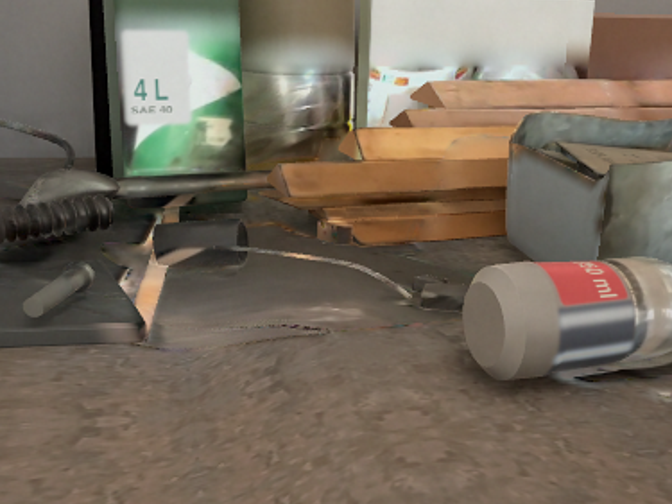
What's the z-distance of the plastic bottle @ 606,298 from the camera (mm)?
532
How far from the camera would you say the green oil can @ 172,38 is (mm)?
837
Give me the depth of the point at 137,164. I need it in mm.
845
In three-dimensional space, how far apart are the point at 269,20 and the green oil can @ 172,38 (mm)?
114
